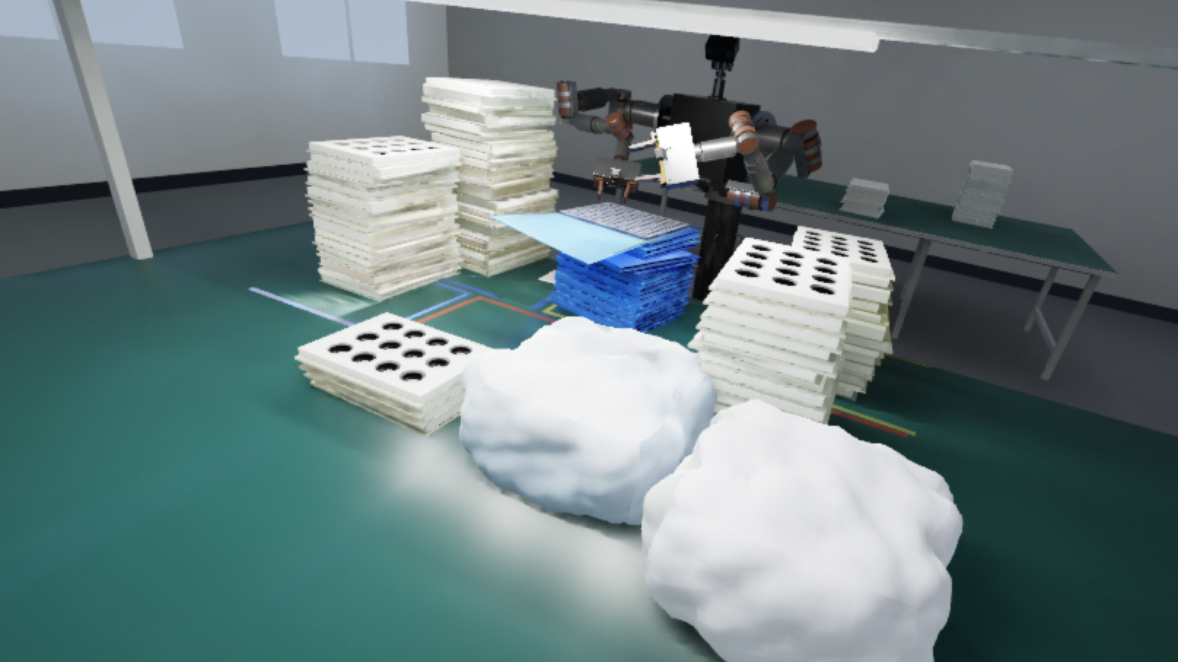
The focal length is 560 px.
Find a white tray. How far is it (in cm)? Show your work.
Location: (365, 149)
Endpoints: (328, 156), (456, 147)
Apparent span = √((456 - 328)² + (156 - 147)²) = 128 px
Actual span ≈ 35.6 cm
Distance = focal length × actual span / apparent span = 560 × 35.6 / 128 = 155.8 cm
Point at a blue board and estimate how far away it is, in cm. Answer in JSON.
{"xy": [569, 236], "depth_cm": 145.0}
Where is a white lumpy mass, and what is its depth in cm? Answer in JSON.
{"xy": [735, 544], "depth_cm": 68.2}
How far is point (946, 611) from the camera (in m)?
0.651
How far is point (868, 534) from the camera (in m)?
0.682
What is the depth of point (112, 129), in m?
1.547
